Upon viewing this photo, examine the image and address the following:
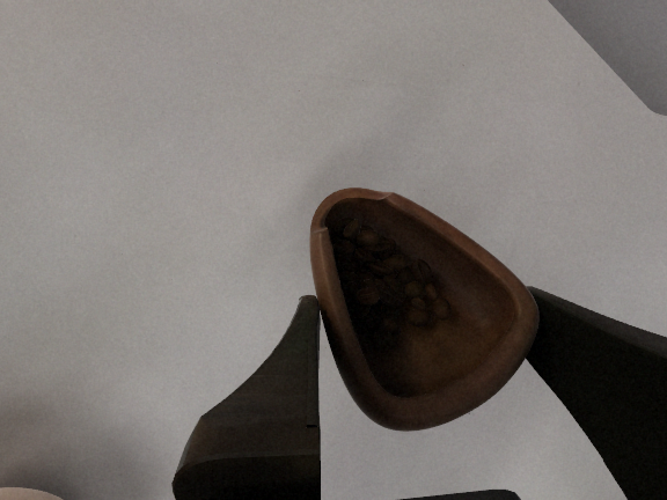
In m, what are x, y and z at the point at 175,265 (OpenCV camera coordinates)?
(-0.116, 0.012, 0.211)

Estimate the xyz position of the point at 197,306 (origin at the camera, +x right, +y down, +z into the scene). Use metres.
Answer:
(-0.100, 0.041, 0.214)

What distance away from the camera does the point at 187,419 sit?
0.688 feet

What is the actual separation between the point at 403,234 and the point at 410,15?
9.03 inches

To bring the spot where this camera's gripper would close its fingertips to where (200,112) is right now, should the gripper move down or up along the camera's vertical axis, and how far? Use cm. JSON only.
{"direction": "up", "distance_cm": 12.7}

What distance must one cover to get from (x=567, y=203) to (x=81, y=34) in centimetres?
41.6

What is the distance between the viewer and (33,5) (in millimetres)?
196

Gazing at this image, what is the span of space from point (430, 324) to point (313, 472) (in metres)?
0.092

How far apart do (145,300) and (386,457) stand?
0.221 m

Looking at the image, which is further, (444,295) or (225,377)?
(225,377)

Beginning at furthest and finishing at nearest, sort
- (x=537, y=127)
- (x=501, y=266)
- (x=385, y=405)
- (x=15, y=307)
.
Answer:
(x=537, y=127)
(x=15, y=307)
(x=501, y=266)
(x=385, y=405)

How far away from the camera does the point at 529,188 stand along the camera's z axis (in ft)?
0.912

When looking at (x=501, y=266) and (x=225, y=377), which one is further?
(x=225, y=377)

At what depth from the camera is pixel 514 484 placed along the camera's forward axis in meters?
0.265

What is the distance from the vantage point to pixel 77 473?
193mm

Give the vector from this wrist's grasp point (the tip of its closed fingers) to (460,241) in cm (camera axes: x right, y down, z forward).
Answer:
(1.5, -2.8, -0.7)

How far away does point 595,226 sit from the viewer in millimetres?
292

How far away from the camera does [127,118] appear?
20.7cm

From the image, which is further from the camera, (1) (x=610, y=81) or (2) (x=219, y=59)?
(1) (x=610, y=81)

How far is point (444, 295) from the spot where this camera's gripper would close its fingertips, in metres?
0.018

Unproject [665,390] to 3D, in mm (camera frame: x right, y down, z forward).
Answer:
(80, 34, 77)

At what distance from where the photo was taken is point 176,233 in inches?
8.35

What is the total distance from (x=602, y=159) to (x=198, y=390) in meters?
0.407

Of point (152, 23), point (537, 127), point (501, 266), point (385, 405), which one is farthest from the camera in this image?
point (537, 127)

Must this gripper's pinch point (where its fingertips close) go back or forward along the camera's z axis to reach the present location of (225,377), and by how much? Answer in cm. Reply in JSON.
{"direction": "forward", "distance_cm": 9.1}

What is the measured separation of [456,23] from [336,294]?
0.942ft

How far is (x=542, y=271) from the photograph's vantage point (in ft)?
0.913
